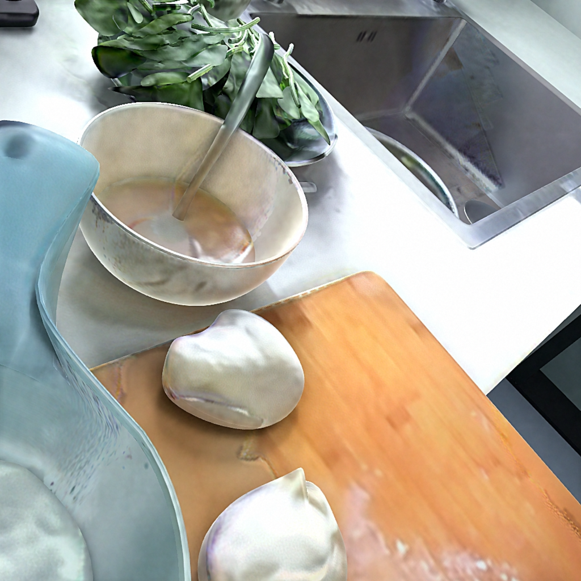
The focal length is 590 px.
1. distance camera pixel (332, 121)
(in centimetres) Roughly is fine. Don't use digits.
fifty-three centimetres
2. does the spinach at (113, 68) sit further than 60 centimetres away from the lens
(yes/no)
no
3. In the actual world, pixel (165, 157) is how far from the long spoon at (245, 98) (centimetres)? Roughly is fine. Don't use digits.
seven centimetres
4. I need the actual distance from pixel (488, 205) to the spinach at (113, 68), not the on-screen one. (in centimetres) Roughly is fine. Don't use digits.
eighty-two centimetres
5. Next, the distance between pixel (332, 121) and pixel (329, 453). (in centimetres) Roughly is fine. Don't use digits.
thirty-three centimetres
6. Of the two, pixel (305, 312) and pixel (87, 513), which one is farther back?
pixel (305, 312)
